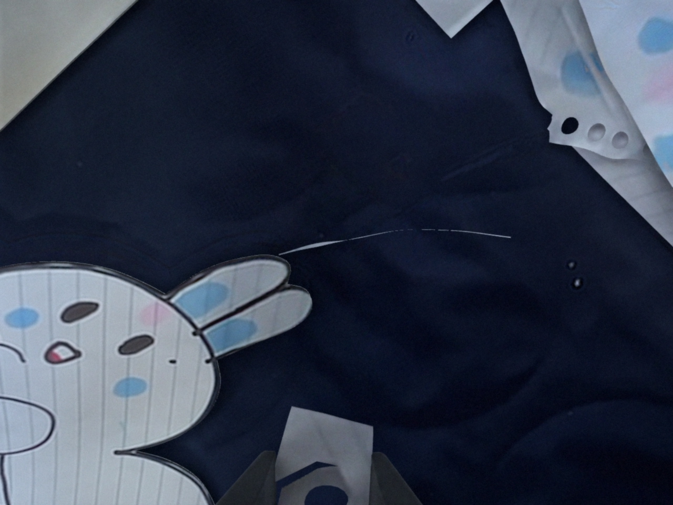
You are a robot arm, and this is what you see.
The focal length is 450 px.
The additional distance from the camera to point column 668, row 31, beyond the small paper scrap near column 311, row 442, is 0.023 metres.
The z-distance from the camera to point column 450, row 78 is 0.138 metres.
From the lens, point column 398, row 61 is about 0.137 metres away.
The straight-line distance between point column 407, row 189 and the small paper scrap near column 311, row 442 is 0.082 metres.
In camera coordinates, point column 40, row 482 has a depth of 0.157 metres.
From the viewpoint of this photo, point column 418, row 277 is 0.150 metres away.
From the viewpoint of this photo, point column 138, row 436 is 0.156 metres away.
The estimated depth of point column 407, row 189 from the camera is 0.145 metres.
